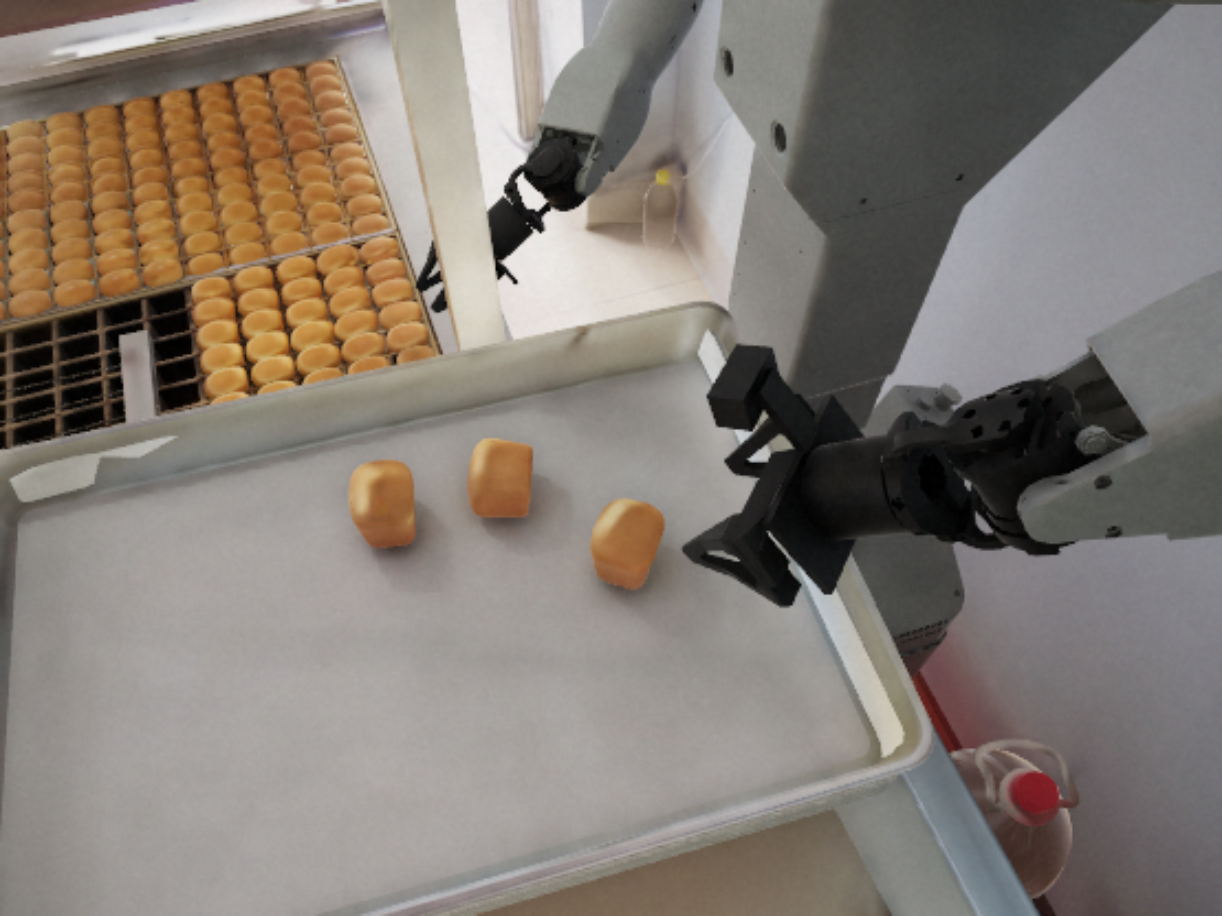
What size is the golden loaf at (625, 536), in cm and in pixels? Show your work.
Actual size ≈ 6.4 cm
Opposite edges: (610, 583), (638, 500)
Size in pixels = √((638 − 610)² + (583 − 500)²) = 88 px
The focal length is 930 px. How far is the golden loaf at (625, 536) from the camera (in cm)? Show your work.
Distance from the camera = focal length × actual size ÷ size in pixels = 930 × 6.4 ÷ 88 = 67.6 cm
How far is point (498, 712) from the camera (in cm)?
63.6
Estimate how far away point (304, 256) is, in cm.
144.4
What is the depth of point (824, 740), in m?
0.622
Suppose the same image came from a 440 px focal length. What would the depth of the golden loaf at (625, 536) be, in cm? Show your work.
Distance from the camera = focal length × actual size ÷ size in pixels = 440 × 6.4 ÷ 88 = 32.0 cm
